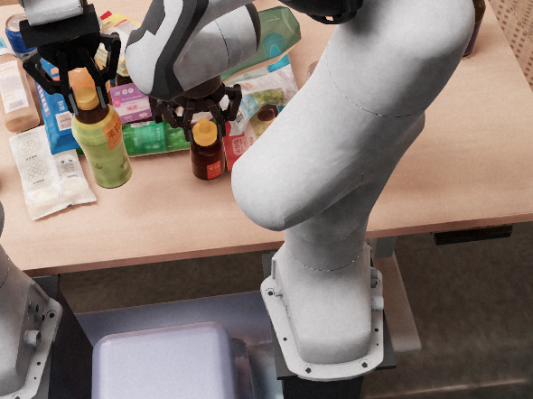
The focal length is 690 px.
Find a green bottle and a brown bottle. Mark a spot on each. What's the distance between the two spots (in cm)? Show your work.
Green bottle: pixel (106, 135), depth ≈ 98.6 cm
Brown bottle: pixel (24, 116), depth ≈ 127.1 cm
Offset across the image ≈ 20.3 cm
Depth offset = 127.1 − 98.6 = 28.5 cm
Straight-line distance = √(offset across the image² + depth offset²) = √(20.3² + 28.5²) = 35.0 cm
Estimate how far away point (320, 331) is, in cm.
95.1
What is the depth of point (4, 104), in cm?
127.6
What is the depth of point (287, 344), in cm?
101.0
